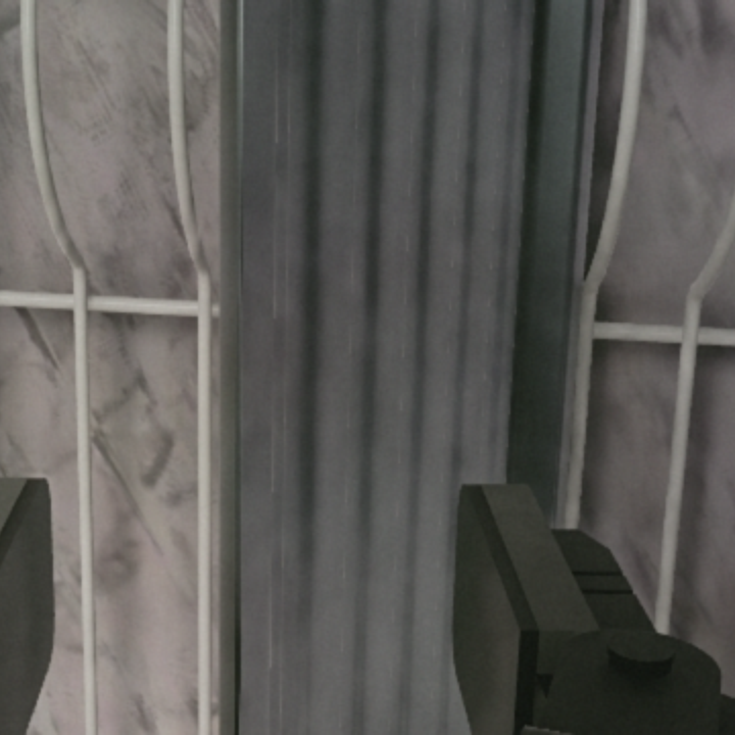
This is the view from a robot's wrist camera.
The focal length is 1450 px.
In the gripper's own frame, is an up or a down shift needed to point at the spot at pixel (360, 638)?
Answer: down
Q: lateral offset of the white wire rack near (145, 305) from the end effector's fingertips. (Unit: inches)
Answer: 1.0 left
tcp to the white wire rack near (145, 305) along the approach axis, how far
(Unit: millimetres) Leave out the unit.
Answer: 169
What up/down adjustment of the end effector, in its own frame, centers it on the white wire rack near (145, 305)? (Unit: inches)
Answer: 0.5 down
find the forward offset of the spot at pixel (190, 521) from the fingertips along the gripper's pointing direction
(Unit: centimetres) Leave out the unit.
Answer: 18.6
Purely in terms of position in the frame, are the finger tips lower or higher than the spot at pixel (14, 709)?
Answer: higher
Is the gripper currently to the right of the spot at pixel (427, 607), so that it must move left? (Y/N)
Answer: N
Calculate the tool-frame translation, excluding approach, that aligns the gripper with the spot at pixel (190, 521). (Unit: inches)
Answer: 0.7 left, then 2.8 down
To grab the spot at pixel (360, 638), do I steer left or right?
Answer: right
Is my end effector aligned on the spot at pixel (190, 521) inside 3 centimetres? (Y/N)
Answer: N
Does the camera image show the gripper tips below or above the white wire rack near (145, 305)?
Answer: below
